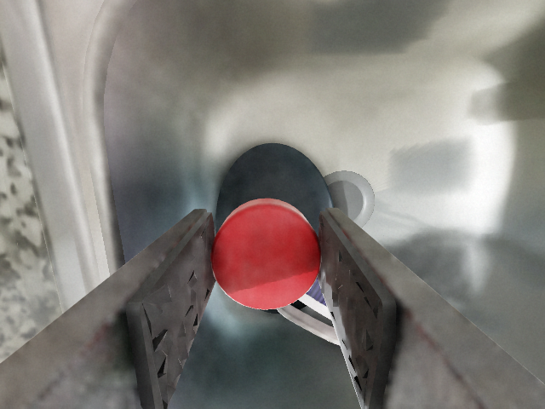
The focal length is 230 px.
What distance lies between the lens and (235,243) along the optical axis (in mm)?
67

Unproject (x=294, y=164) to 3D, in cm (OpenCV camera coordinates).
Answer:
(2.7, -4.9, 28.3)

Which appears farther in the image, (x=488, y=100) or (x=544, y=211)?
(x=488, y=100)

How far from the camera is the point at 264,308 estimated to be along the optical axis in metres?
0.071

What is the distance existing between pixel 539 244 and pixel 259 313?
1.071ft

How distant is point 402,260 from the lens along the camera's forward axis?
32.3 cm

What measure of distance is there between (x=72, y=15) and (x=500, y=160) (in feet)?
1.319

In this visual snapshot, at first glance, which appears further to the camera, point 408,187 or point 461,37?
point 408,187

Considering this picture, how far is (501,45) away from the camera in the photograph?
21.8 centimetres

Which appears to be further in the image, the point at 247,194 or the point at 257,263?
the point at 247,194

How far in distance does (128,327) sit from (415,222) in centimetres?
35.2

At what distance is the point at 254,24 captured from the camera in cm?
18.6

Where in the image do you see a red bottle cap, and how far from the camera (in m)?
(252, 244), 0.068 m

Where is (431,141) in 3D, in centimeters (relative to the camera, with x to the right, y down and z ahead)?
(19.9, -7.9, 29.1)

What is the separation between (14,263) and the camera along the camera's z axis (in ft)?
0.450

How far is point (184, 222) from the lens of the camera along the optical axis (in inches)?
2.46

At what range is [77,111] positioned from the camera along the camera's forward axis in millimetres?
123

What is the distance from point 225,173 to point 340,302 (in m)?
0.256
